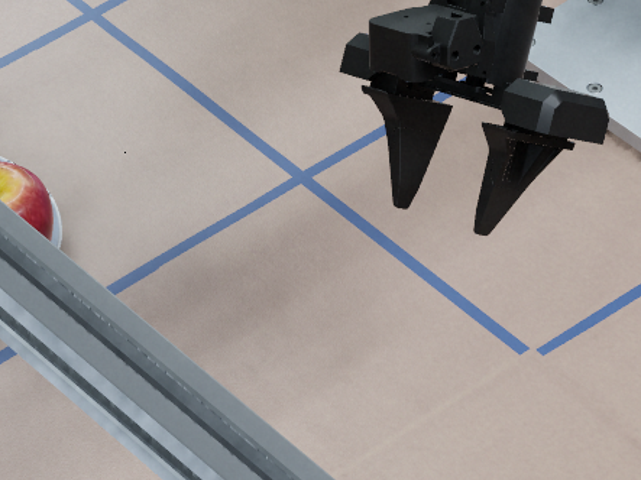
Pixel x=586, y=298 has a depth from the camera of 2.64m.
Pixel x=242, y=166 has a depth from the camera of 2.75m.
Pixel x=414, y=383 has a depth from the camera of 2.59m.
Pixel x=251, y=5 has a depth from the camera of 2.88m.
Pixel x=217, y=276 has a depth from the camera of 2.67m.
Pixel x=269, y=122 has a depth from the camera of 2.78m.
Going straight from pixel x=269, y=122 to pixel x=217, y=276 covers 0.16m.
